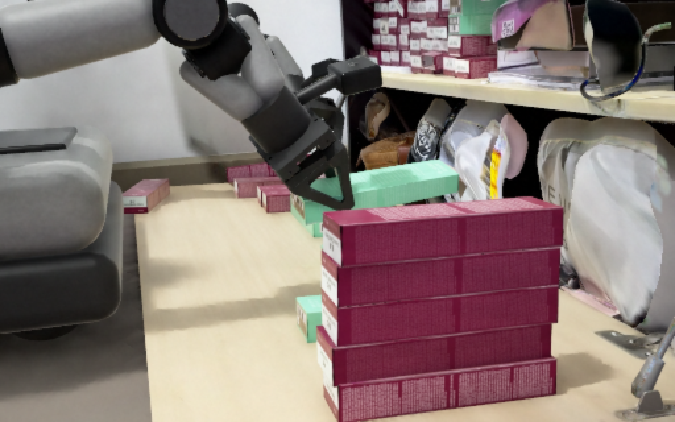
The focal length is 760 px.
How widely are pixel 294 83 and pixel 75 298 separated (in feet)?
1.798

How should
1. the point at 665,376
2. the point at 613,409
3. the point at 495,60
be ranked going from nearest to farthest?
1. the point at 613,409
2. the point at 665,376
3. the point at 495,60

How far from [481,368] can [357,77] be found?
1.003ft

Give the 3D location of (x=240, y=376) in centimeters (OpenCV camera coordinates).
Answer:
(-8.0, 13.6, 62.9)

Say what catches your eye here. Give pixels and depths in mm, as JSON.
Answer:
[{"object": "dark magenta box", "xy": [417, 322], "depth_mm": 547}]

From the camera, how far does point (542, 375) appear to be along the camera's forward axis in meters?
0.579

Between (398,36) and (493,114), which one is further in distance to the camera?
(398,36)

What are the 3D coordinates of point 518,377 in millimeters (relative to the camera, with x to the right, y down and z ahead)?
(136, 125, 574)

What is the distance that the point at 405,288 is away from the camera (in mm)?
539

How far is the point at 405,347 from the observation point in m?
0.548

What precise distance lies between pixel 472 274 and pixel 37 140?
1.804ft

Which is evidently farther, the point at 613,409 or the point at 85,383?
the point at 85,383

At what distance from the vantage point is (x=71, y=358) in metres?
0.774

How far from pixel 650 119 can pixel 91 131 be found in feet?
2.375

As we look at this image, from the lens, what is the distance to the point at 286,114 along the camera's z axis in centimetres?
71.0

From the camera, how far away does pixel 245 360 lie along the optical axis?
661mm

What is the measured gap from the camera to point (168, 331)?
2.401ft

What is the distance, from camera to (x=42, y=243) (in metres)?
0.709
